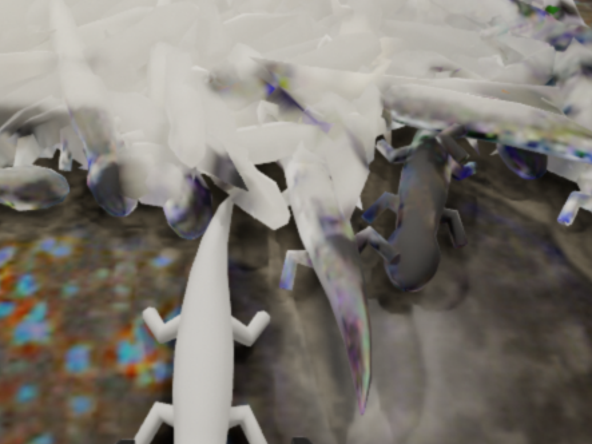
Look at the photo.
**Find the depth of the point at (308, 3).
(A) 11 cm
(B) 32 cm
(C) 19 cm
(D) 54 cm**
(C) 19 cm

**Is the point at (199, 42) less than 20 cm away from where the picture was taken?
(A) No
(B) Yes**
(B) Yes

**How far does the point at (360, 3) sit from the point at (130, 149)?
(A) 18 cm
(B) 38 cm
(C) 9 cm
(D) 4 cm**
(C) 9 cm

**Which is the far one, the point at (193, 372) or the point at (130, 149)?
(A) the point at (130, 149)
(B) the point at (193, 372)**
(A) the point at (130, 149)

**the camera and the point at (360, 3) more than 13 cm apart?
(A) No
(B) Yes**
(B) Yes

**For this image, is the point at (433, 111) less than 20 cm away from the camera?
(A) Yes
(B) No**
(A) Yes

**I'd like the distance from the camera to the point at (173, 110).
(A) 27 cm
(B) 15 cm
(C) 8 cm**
(B) 15 cm

